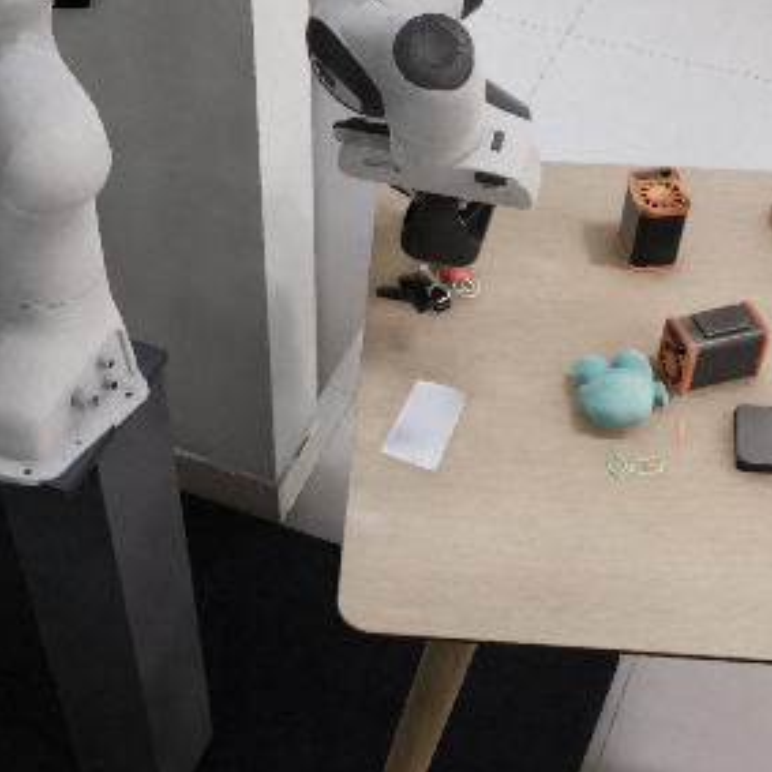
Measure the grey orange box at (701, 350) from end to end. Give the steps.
True size ≈ 11.8 cm
Opposite edges: (657, 360), (769, 335)
Size in pixels = √((769 - 657)² + (360 - 335)²) = 115 px
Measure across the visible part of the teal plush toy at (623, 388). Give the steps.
True size ≈ 9.1 cm
Opposite edges: (578, 395), (662, 384)
Size in pixels = √((662 - 578)² + (395 - 384)²) = 85 px
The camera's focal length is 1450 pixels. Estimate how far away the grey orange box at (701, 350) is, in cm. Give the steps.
Distance from the camera = focal length · true size / size in pixels = 1450 · 11.8 / 115 = 148.8 cm
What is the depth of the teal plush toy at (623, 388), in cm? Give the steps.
Distance from the camera = focal length · true size / size in pixels = 1450 · 9.1 / 85 = 155.2 cm
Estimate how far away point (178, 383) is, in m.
2.25
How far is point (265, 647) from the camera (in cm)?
223.0
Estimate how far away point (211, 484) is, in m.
2.39
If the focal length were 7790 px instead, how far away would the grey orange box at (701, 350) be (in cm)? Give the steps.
Distance from the camera = focal length · true size / size in pixels = 7790 · 11.8 / 115 = 799.3 cm
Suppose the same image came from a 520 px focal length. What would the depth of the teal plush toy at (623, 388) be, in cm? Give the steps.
Distance from the camera = focal length · true size / size in pixels = 520 · 9.1 / 85 = 55.7 cm
